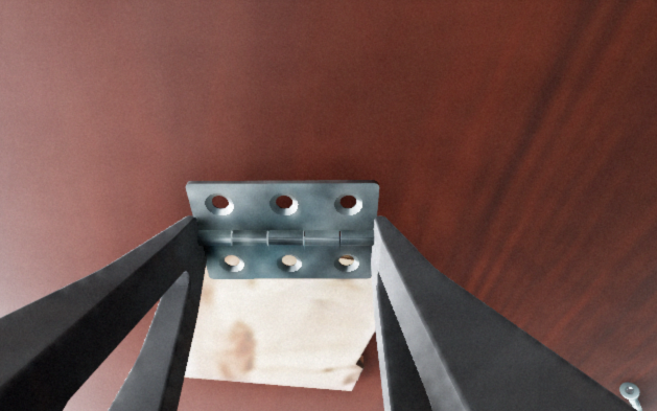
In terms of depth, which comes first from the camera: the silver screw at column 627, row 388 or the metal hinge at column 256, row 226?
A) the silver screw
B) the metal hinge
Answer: B
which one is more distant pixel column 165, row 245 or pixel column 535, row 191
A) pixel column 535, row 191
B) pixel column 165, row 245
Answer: A
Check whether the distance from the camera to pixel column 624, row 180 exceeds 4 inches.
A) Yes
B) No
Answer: A
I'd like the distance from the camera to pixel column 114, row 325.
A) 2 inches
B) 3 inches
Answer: B
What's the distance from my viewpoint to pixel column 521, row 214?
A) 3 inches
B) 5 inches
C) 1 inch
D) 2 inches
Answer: B
